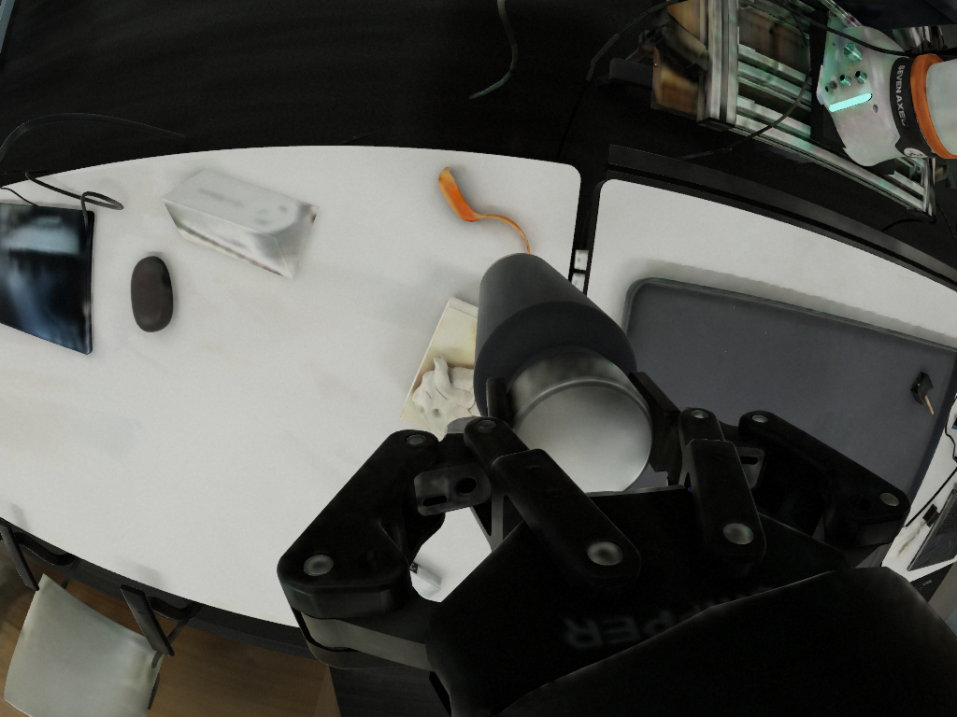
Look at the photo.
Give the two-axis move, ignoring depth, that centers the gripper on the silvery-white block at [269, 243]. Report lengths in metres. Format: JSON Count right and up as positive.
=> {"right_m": -0.255, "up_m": 0.041}
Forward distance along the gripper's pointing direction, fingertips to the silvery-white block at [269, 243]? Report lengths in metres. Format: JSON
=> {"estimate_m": 0.301}
